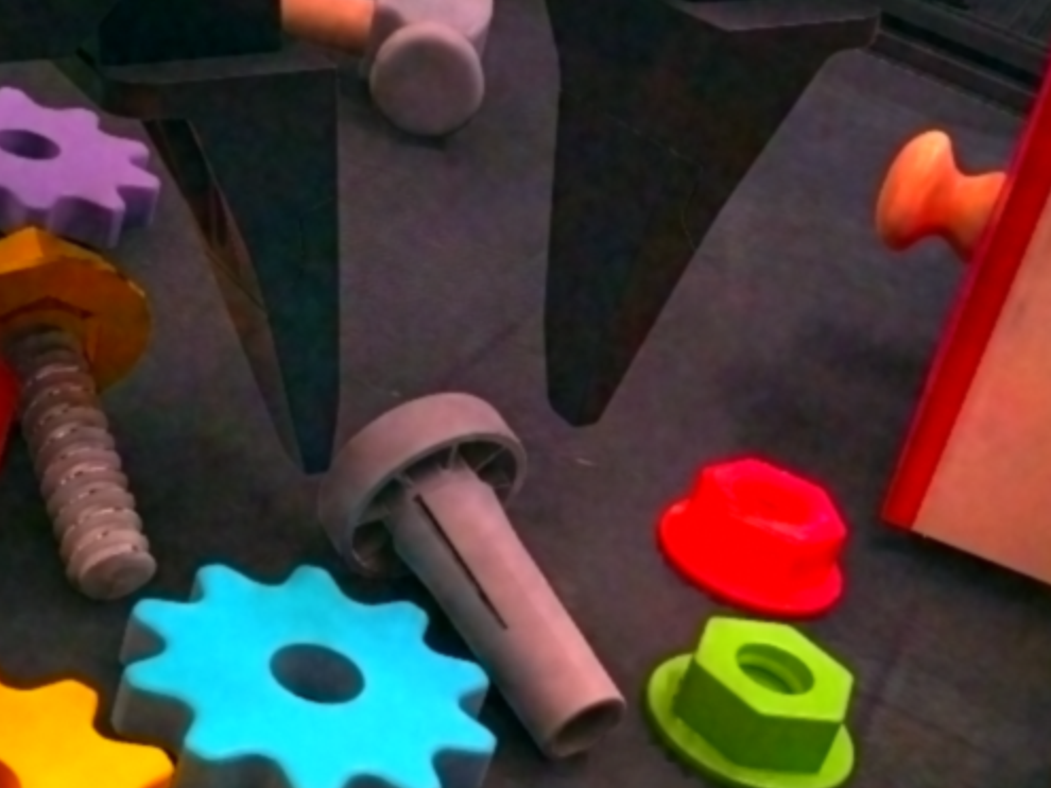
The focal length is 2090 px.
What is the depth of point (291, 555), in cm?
33.3
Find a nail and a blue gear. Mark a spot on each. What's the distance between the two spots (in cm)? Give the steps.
Nail: pixel (421, 453), depth ≈ 31.2 cm
Blue gear: pixel (289, 752), depth ≈ 27.4 cm
Difference across the image ≈ 4.3 cm
Depth difference = 31.2 - 27.4 = 3.8 cm
Distance = √(difference across the image² + depth difference²) = √(4.3² + 3.8²) = 5.7 cm
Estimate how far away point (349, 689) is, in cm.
29.8
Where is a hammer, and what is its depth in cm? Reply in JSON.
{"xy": [434, 45], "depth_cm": 48.7}
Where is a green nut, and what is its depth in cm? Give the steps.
Pixel: (744, 672)
Edge pixels: (687, 654), (846, 778)
Size in pixels = √((846 - 687)² + (778 - 654)²) = 202 px
Physical size ≈ 3.4 cm
Distance = focal length × physical size / size in pixels = 2090 × 3.4 / 202 = 35.2 cm
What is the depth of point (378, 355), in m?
0.400
